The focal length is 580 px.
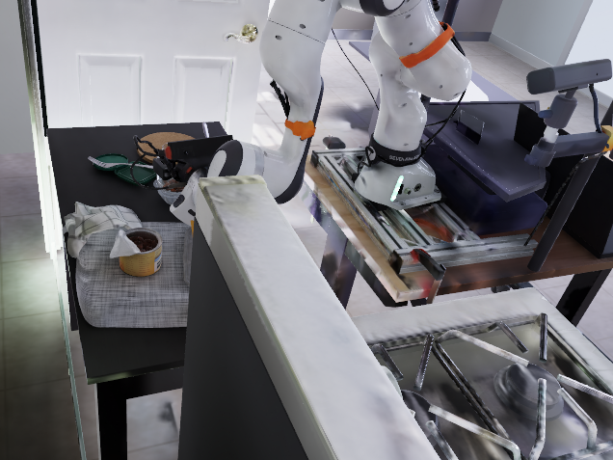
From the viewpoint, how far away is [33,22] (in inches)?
69.43

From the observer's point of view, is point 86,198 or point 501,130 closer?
point 86,198

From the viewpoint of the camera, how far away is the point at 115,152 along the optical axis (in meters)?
1.523

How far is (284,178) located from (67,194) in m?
0.570

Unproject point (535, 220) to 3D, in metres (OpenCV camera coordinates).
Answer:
(0.588, -0.024, 1.556)

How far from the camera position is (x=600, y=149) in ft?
3.016

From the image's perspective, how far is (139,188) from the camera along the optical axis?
4.612 ft

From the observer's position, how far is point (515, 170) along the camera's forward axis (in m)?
1.531

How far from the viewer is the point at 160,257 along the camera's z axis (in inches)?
45.73

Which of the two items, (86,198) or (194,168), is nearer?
(194,168)

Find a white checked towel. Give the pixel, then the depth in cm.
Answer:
(92, 224), 114.5 cm

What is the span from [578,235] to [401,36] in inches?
29.64

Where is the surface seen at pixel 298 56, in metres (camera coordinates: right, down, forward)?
(-0.016, -0.292, 0.989)

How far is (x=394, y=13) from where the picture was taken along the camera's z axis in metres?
1.140

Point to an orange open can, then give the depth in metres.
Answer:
[147, 259], 1.127 metres

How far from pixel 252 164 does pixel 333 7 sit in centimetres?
29.9

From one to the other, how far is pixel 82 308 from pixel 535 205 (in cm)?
113.1

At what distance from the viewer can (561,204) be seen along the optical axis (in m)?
1.329
